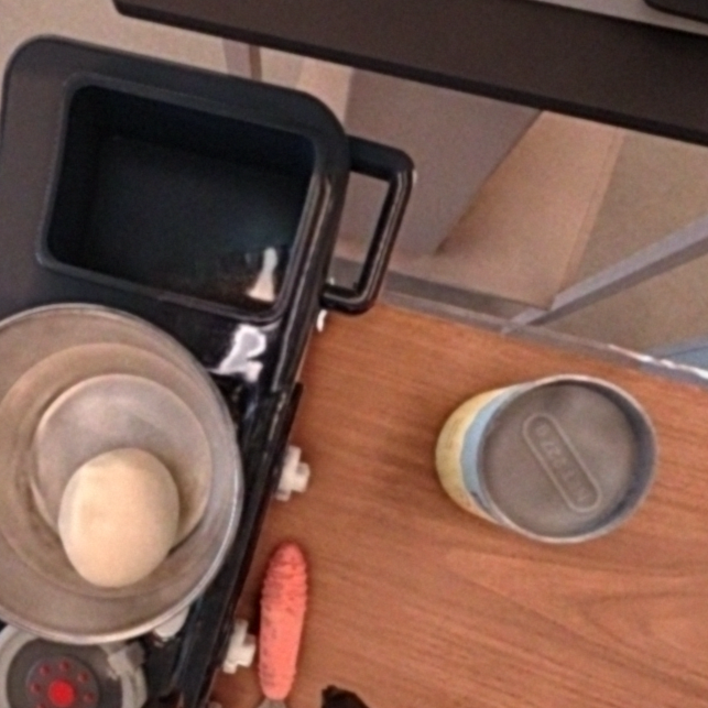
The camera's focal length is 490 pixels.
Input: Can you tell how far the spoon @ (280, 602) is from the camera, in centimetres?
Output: 22.2 centimetres
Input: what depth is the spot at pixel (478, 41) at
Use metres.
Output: 0.305 metres
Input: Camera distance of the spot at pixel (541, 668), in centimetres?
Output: 25.0 centimetres
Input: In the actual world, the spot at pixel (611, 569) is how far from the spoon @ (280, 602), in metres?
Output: 0.166 metres
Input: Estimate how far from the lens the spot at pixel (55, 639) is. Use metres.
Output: 0.134 metres
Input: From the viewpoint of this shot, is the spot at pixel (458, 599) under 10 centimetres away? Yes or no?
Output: no
